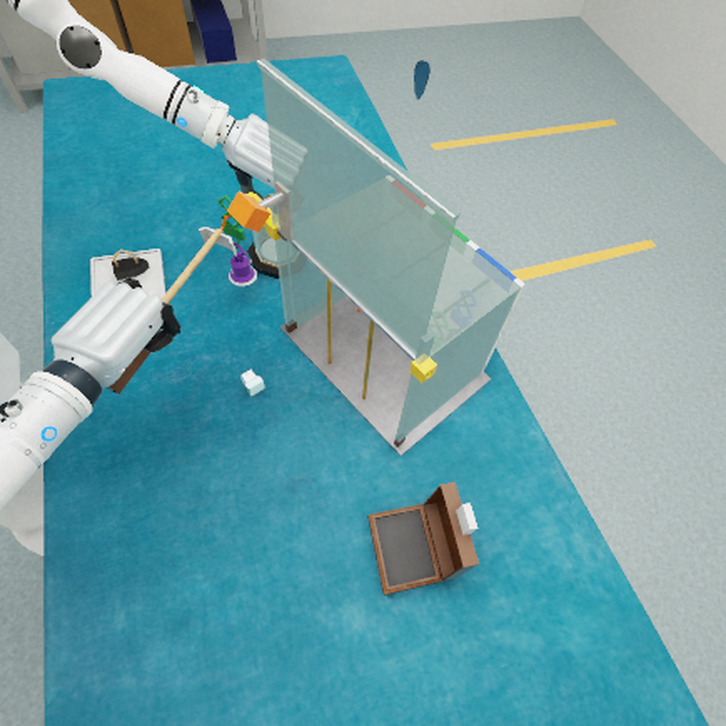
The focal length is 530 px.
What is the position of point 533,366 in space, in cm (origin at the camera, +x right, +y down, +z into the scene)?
(56.9, 1.1, 170.7)

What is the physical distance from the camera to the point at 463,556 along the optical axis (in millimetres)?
609

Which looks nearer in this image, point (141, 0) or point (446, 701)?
point (446, 701)

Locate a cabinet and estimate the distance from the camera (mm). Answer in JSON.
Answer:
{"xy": [416, 267], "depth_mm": 475}

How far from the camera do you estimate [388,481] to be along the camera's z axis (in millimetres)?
739

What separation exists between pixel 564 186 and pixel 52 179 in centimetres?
191.5

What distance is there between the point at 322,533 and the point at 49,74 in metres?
2.390

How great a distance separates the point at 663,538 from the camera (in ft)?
4.686

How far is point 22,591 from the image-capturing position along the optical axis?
1.310 meters

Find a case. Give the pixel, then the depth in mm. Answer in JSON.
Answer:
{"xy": [404, 571], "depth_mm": 670}

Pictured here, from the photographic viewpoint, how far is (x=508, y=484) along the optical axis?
0.743 metres

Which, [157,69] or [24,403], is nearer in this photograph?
[24,403]

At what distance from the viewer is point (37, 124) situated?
2.207 meters

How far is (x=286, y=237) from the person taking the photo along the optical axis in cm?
65.8

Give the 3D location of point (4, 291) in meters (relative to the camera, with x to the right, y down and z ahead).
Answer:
(-1.144, -0.232, 1.764)

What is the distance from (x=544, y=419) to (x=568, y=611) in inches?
39.59

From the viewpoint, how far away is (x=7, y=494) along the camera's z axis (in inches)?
18.11

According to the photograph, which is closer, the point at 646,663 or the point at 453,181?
the point at 646,663

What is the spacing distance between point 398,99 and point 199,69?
1.450 m
